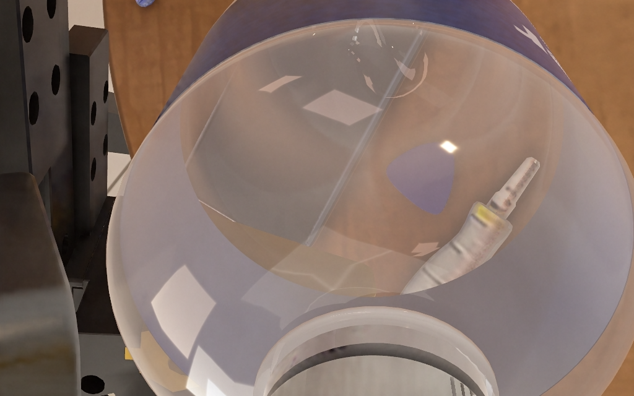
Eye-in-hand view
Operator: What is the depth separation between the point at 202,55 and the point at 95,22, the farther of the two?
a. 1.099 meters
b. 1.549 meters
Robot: a
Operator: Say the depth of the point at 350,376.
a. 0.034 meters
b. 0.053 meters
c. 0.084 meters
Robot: c
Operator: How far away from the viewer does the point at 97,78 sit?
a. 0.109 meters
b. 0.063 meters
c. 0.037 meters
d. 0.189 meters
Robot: d
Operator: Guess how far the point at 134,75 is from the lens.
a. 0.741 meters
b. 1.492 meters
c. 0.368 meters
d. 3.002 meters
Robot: c
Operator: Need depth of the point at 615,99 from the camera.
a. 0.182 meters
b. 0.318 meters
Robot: b
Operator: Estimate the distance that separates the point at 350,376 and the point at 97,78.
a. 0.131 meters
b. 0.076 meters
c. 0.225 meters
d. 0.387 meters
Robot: a
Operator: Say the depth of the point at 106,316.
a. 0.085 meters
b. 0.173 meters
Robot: b
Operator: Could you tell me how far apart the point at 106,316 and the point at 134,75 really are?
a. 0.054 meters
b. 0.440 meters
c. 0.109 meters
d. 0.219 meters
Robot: d
